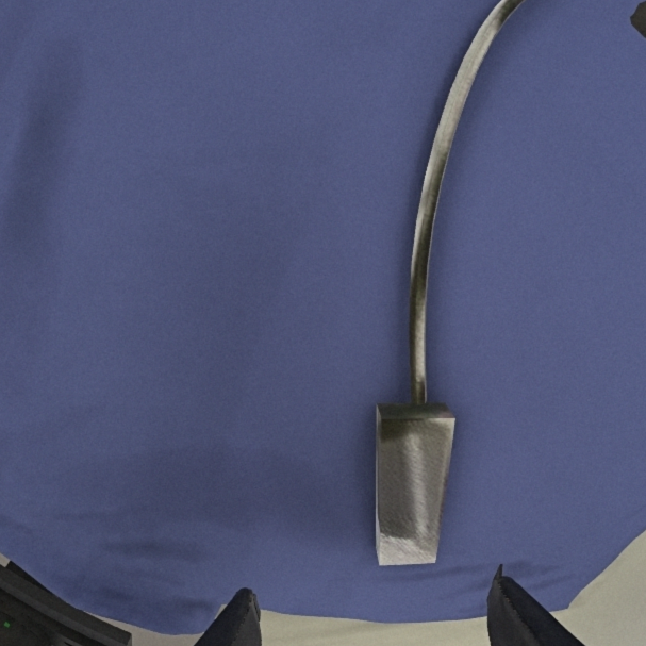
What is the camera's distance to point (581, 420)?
0.139 m

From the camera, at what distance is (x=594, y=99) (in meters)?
0.105

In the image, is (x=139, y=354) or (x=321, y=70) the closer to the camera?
(x=321, y=70)

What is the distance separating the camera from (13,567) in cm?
24.6

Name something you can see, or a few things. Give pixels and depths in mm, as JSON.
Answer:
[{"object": "grey block", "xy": [412, 491], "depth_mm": 135}]

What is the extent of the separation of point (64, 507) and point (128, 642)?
16.5 centimetres

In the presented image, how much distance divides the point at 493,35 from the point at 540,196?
54 millimetres

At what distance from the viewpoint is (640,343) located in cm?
12.7

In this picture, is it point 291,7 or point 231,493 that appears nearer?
point 291,7

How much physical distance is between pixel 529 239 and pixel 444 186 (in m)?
0.033

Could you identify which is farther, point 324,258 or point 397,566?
point 397,566

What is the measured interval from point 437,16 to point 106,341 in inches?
6.05

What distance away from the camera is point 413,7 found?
10.3 cm

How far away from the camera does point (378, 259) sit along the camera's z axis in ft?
0.414

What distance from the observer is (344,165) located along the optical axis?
0.391ft

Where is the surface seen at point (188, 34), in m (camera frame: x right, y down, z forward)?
(-0.043, -0.091, 0.103)

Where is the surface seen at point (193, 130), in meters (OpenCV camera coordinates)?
(-0.040, -0.060, 0.113)

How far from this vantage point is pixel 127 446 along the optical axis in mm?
149
